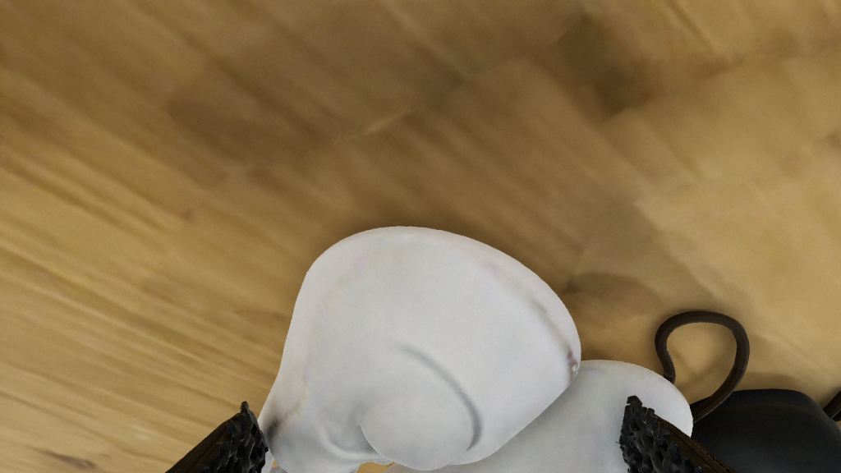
From the tips of the fingers, how far forward along the approach axis is the black mouse cord at pixel (738, 334)?
A: 0.6in B: 1.2in
B
In 3D, how far are the fingertips from the spot at pixel (787, 456)?
A: 2.8in B: 4.9in
B
Tell me how to nudge the arm so it's aiming right at the black mouse cord at pixel (738, 334).
A: 3.6in left; 0.1in up B: 3.6in right; 0.1in up
B
If the end effector wanted to touch the spot at pixel (740, 444), how should it shift along each of its own axes?
A: 4.0in right; 1.6in down; 1.0in forward B: 4.0in right; 1.6in up; 1.0in forward C: 4.0in left; 1.6in up; 1.0in forward D: 4.0in left; 1.6in down; 1.0in forward
A
What forward distance along the gripper's axis separates the fingertips from the spot at pixel (784, 415)?
A: 1.2in B: 2.2in
A
Is it a move to the right to line the TCP up with the spot at pixel (784, 415)?
A: No B: Yes
B
